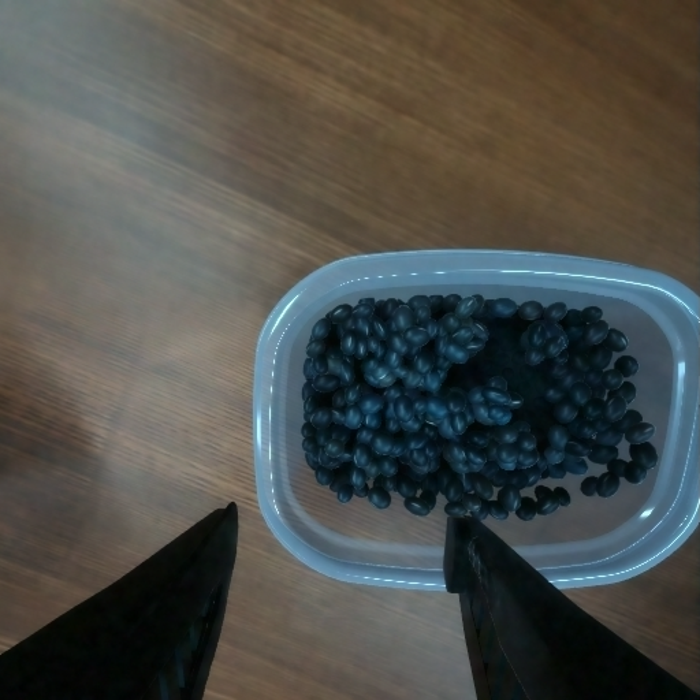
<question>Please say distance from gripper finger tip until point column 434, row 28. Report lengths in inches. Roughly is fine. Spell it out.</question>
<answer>nine inches</answer>
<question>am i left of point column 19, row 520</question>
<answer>no</answer>
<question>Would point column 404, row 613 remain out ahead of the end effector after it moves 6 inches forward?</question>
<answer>no</answer>
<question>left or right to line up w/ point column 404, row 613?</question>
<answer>right</answer>
